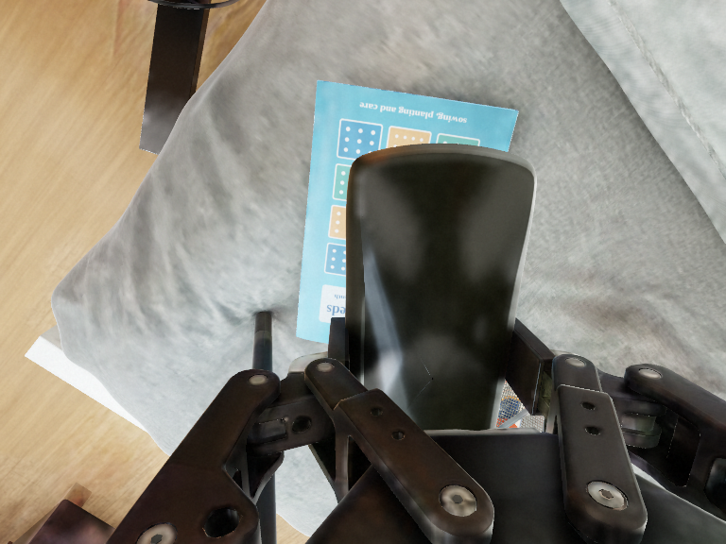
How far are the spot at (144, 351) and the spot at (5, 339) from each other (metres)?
0.86 m
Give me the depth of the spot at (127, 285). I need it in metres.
0.48 m
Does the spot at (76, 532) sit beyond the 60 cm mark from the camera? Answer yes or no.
yes
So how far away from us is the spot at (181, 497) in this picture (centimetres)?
7 cm
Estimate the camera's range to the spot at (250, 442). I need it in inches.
4 in
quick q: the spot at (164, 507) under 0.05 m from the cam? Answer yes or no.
no
